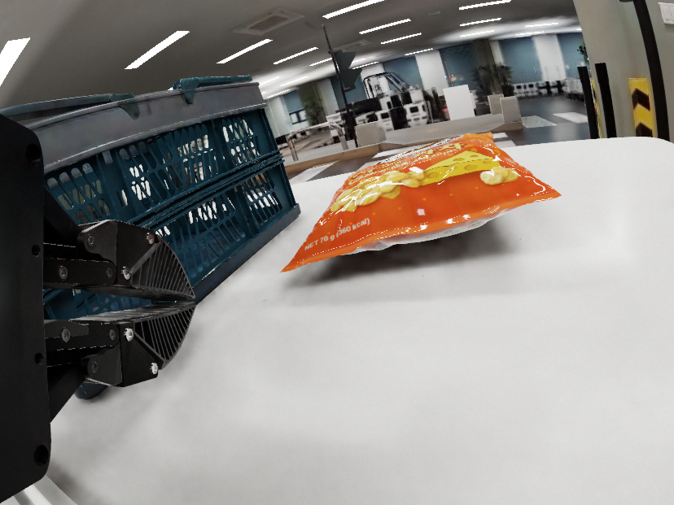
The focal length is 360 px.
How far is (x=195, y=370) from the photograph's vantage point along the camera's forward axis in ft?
0.553

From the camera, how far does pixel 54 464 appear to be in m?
0.112

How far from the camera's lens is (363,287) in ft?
0.681

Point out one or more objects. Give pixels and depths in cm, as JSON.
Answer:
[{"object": "dark blue crate", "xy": [77, 146], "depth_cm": 16.3}, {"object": "orange snack bag", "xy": [452, 179], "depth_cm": 20.1}]

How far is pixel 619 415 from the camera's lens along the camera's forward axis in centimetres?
8.2

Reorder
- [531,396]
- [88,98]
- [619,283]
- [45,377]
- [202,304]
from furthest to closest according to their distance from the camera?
[202,304], [88,98], [619,283], [531,396], [45,377]

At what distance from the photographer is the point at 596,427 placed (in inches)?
3.25

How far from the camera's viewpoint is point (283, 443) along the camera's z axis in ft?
0.371

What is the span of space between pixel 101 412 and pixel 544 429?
198 millimetres

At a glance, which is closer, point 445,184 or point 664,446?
point 664,446

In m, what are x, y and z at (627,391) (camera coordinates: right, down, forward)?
(0.099, 0.043, 0.088)

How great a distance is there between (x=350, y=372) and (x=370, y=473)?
0.168 feet

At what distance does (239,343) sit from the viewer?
0.603 feet

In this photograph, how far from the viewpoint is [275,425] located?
0.122 meters

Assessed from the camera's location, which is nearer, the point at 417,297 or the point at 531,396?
the point at 531,396

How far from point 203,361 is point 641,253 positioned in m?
0.249

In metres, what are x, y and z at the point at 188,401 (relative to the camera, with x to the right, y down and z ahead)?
(-0.067, 0.068, 0.146)
